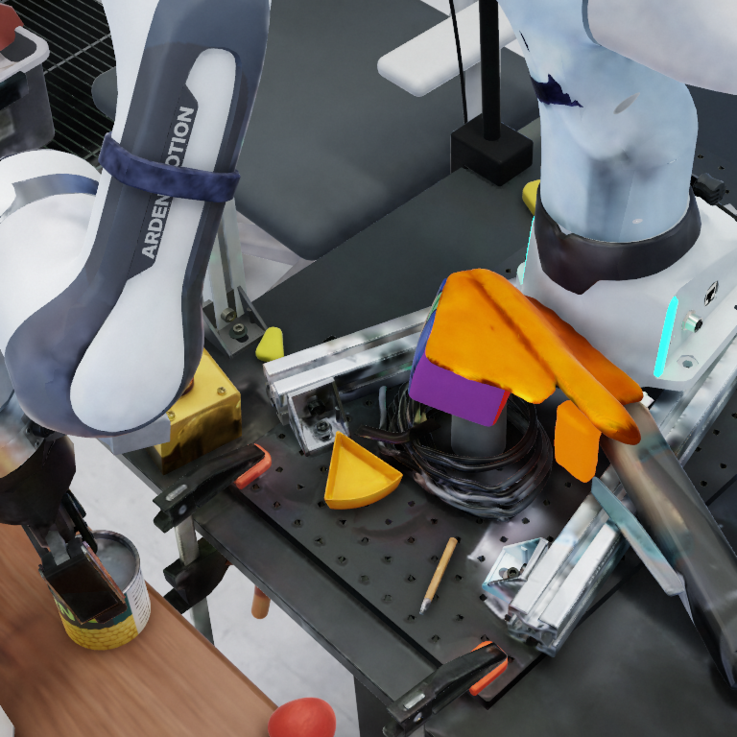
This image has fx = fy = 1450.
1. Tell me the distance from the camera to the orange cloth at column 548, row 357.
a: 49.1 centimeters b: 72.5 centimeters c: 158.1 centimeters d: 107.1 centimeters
d
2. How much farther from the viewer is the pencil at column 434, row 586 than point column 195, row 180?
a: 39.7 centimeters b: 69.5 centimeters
a
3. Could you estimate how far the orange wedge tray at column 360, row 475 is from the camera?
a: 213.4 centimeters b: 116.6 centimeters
b
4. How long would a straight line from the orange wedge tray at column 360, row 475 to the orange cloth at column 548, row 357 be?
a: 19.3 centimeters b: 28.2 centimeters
a
